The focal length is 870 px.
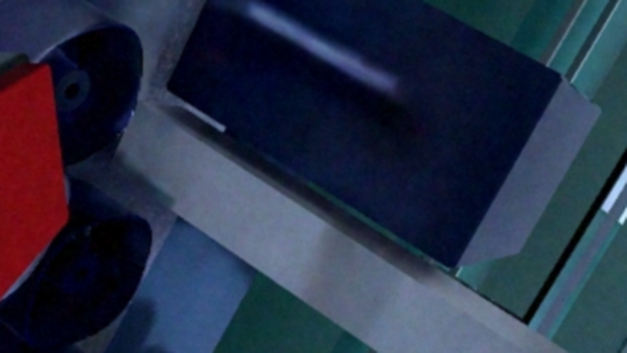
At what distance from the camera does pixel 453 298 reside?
1.609ft

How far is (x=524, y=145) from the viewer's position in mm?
485

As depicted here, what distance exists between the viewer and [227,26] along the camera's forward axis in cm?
56.9

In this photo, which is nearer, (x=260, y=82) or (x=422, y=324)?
(x=422, y=324)

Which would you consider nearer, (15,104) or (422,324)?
(15,104)

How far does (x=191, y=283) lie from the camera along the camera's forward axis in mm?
775

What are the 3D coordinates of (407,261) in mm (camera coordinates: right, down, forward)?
(56, 51, 518)

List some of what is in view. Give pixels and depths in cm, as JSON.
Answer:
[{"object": "dark box", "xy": [305, 13], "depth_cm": 54.5}]

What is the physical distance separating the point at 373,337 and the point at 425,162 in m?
0.106

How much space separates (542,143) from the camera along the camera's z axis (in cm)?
52.1

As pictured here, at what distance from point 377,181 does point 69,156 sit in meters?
0.174

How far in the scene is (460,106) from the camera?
50.0cm

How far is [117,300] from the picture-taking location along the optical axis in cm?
51.4

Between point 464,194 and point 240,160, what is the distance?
0.479ft

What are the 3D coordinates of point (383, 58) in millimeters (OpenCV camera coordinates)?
(42, -70, 522)

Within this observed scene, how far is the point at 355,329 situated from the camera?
1.658 ft

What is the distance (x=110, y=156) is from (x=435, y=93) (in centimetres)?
21.8
